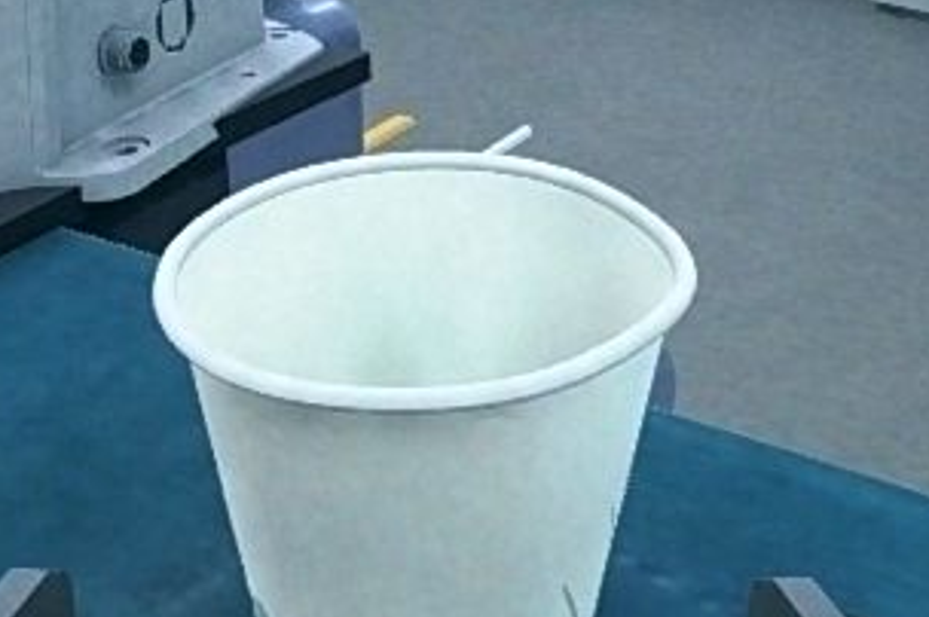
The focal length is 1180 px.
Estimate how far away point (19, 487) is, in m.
0.249
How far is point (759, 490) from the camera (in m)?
0.246
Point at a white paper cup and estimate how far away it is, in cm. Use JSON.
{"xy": [481, 432], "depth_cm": 14.0}
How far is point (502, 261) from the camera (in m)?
0.197
